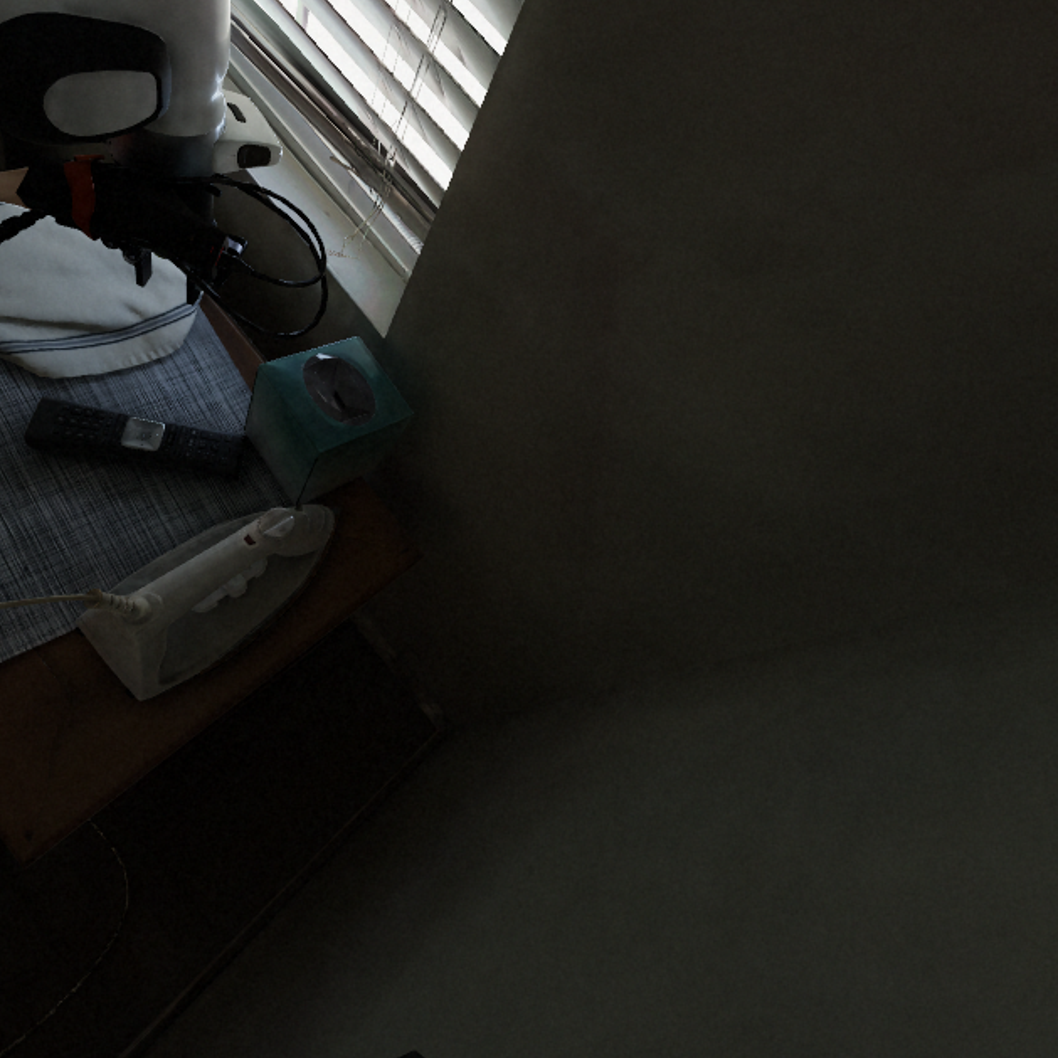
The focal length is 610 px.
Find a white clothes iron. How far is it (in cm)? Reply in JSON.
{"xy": [172, 641], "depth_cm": 52.1}
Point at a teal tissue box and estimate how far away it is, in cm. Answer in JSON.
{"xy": [357, 409], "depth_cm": 62.4}
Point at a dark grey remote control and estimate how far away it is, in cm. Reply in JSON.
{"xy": [111, 436], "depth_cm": 60.8}
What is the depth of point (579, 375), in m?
0.530
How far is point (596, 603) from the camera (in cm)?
68.0
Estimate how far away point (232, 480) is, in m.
0.656
